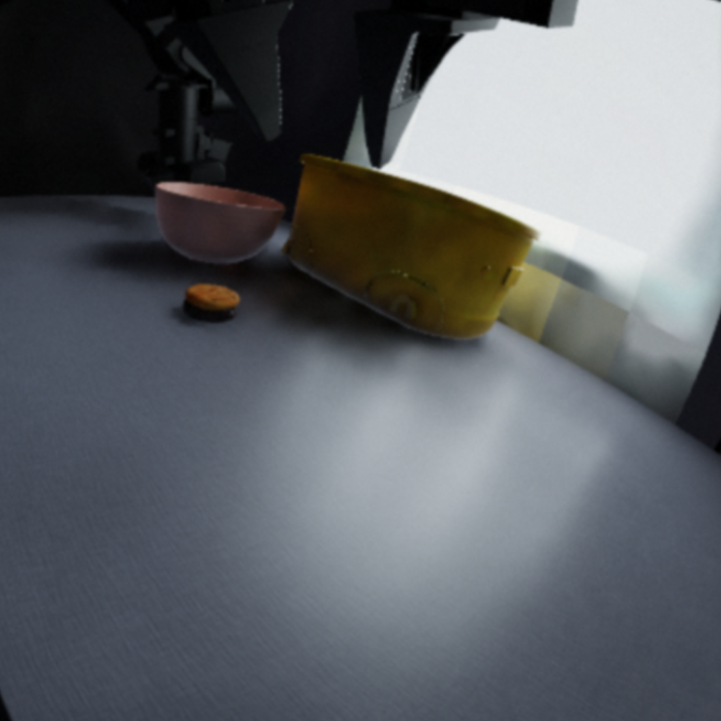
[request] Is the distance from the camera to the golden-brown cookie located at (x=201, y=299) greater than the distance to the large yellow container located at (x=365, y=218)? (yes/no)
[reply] no
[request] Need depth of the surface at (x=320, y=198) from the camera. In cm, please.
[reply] 41.9 cm
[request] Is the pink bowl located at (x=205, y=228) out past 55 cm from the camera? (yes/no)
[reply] no
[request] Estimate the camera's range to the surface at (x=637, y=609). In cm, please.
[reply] 14.4 cm
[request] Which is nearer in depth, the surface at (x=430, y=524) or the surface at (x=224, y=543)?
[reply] the surface at (x=224, y=543)
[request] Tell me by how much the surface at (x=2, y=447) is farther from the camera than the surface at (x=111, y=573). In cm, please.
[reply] 2.2 cm
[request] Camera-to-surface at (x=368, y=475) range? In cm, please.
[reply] 19.6 cm
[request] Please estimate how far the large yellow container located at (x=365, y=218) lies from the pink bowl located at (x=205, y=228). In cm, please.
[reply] 15.5 cm
